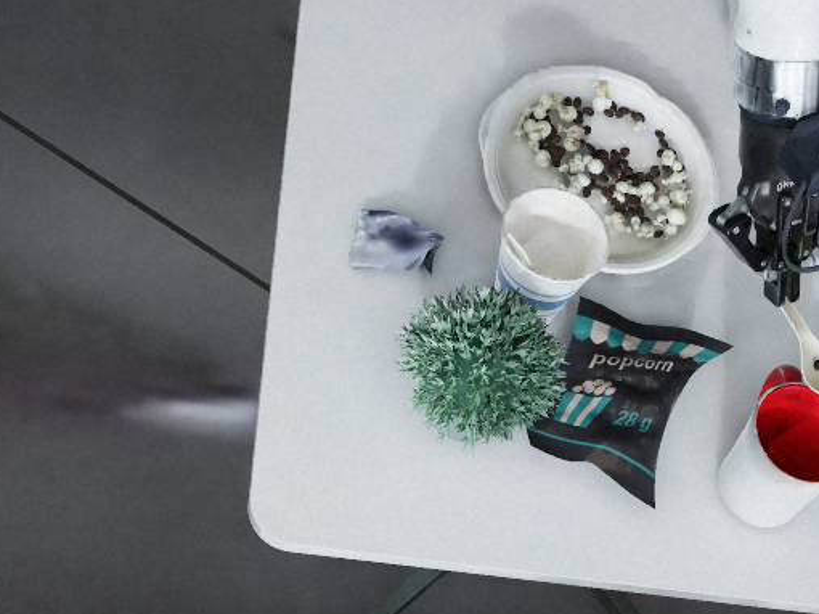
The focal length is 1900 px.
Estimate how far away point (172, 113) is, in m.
2.504
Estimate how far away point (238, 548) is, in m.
2.234
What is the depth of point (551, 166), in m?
1.710
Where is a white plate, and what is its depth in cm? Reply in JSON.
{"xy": [628, 251], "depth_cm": 168.8}
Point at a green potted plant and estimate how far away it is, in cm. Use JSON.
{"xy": [464, 378], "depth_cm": 146.3}
